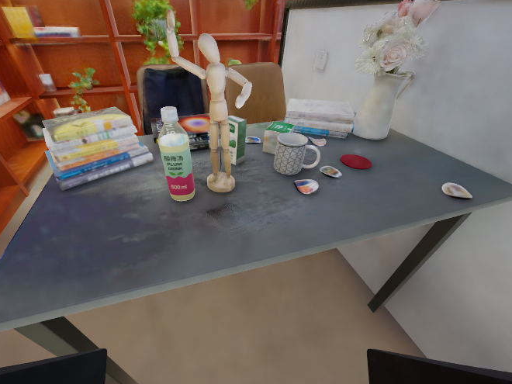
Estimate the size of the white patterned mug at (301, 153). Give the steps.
Real span ≈ 11.5 cm
Endpoints: (275, 153), (320, 153)
Apparent span = 320 - 275 = 45 px
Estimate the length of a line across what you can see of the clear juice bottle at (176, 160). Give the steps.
Real span ≈ 5.7 cm
Endpoints: (163, 163), (190, 159)
Apparent span = √((190 - 163)² + (163 - 159)²) = 27 px
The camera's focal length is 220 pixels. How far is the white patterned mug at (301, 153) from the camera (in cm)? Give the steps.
Distance from the camera = focal length × real span / apparent span = 220 × 11.5 / 45 = 56.2 cm
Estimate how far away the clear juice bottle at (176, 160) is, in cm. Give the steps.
Distance from the camera = focal length × real span / apparent span = 220 × 5.7 / 27 = 46.4 cm
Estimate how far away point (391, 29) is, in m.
0.646
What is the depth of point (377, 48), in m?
0.635
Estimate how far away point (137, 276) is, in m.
0.368
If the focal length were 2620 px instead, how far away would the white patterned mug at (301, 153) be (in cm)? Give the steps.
Distance from the camera = focal length × real span / apparent span = 2620 × 11.5 / 45 = 669.6 cm
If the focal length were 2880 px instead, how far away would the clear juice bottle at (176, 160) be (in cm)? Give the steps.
Distance from the camera = focal length × real span / apparent span = 2880 × 5.7 / 27 = 608.0 cm
